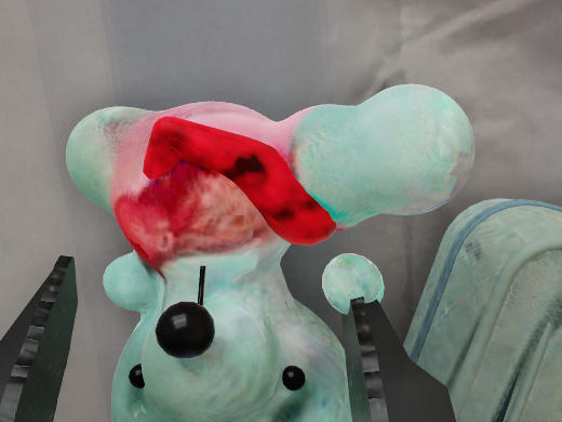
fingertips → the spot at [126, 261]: 1 inch
